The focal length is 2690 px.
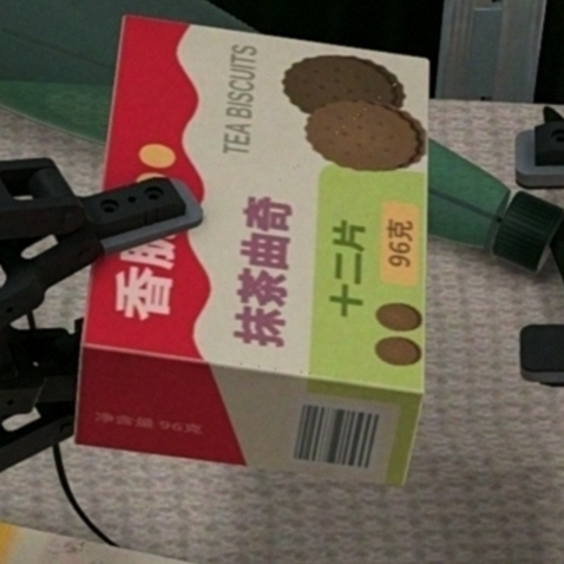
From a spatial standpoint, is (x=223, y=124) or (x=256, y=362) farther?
(x=223, y=124)

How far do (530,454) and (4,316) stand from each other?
317 mm

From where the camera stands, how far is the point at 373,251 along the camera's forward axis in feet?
2.89

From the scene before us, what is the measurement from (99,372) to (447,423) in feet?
0.96

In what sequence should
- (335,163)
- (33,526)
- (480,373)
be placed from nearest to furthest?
1. (335,163)
2. (33,526)
3. (480,373)

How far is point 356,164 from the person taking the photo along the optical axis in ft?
2.99

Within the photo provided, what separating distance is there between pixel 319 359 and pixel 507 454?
0.28 meters

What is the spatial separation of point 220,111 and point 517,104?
361 millimetres

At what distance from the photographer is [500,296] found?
1.17 metres

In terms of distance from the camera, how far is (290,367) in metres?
0.84

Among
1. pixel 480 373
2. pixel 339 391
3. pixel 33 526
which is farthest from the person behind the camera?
pixel 480 373

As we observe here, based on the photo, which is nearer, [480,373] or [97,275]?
[97,275]

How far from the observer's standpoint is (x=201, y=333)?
852mm

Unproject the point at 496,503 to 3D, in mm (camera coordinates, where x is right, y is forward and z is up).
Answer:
(87, 1088, -90)

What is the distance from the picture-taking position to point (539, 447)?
3.644ft

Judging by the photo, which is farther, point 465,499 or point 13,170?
point 465,499

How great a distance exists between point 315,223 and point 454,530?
0.755 ft

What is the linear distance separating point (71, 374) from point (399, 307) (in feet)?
0.39

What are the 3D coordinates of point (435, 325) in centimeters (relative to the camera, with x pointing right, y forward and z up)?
(6.6, 115.9, -1.9)

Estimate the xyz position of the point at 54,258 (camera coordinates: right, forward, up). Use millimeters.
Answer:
(-73, 863, 7)

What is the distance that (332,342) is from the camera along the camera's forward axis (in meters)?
0.85

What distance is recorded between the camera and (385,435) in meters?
0.86

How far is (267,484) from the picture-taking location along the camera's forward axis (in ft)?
3.58
